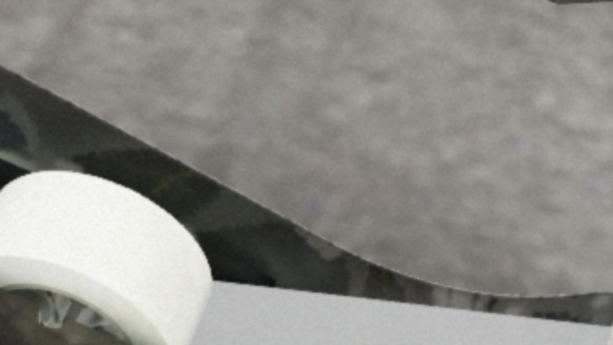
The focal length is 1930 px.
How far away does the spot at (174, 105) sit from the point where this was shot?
42.8cm.
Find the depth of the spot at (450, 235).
41.2cm.
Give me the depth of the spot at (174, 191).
34.6cm.
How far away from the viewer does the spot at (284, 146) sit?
42.4cm.
